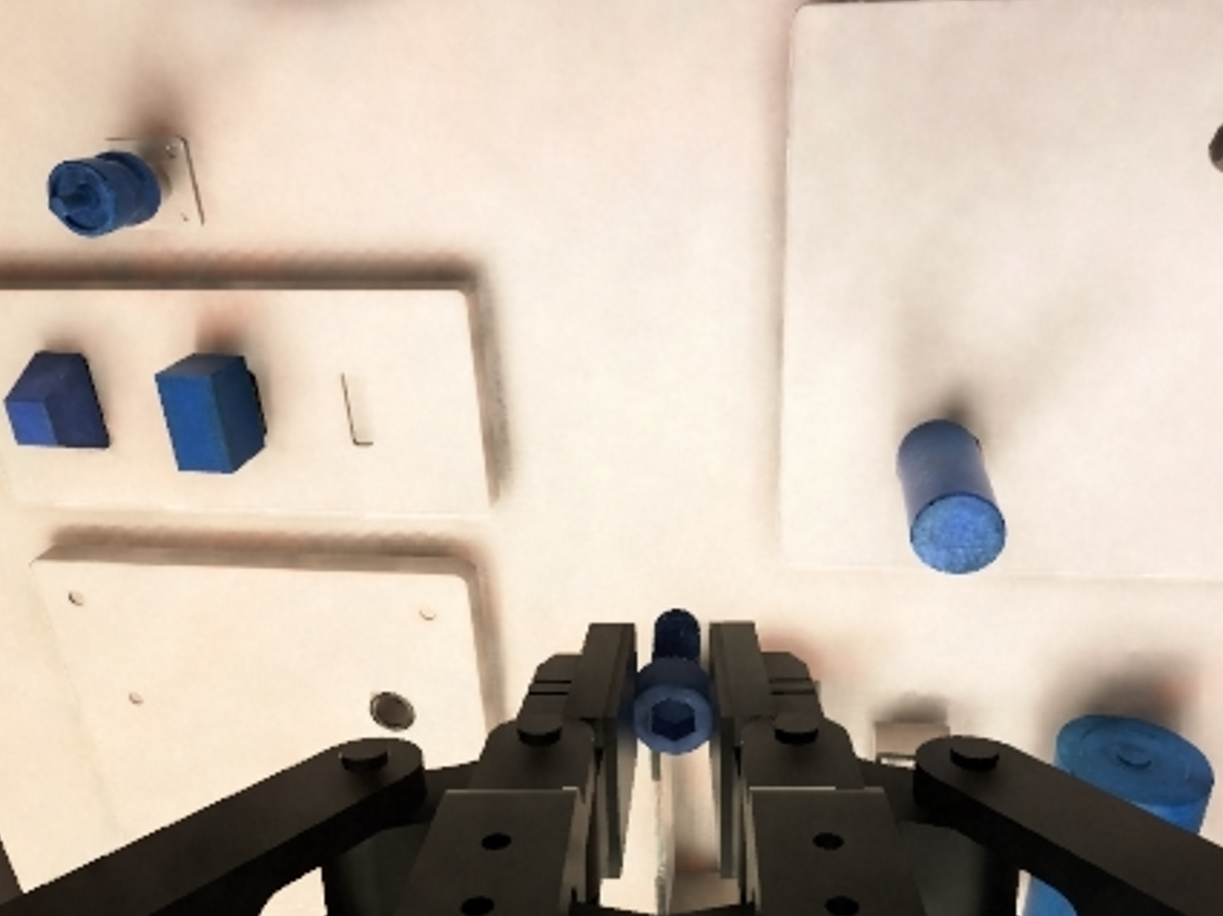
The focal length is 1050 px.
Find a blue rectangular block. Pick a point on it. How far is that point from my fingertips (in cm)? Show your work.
Where the fingertips would meet: pixel (672, 700), depth ≈ 15.5 cm
Blue rectangular block: pixel (199, 397), depth ≈ 21.2 cm
Ahead = object depth − fingertip depth = 21.2 − 15.5 = 5.7 cm
Right of the fingertips ≈ -9.5 cm
Down from the fingertips ≈ -5.4 cm
Total distance = √(ahead² + right² + down²) = √(5.7² + (-9.5)² + (-5.4)²) = 12.3 cm
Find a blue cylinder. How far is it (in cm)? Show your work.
Position in the image: (960, 495)
Opposite edges: (904, 512), (989, 484)
Size in the image = √((989 − 904)² + (512 − 484)²) = 89 px
Actual size ≈ 1.5 cm
Distance from the camera = focal length × actual size / size in the image = 1050 × 1.5 / 89 = 17.7 cm
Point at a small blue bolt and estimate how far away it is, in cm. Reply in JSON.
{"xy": [673, 716], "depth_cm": 15.9}
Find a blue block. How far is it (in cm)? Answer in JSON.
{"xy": [64, 403], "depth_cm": 22.3}
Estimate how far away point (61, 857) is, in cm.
31.7
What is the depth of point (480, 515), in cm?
23.4
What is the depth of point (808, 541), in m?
0.221
